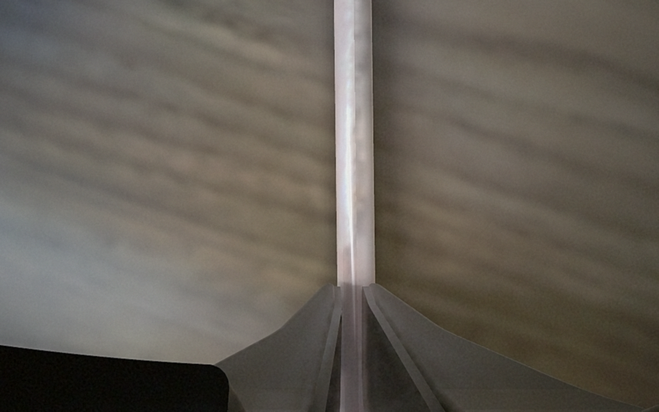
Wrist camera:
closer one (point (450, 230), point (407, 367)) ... point (407, 367)
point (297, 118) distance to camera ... 13.1 centimeters
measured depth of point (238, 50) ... 13.0 centimeters
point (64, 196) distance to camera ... 12.9 centimeters
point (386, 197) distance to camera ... 13.1 centimeters
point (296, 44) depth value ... 13.1 centimeters
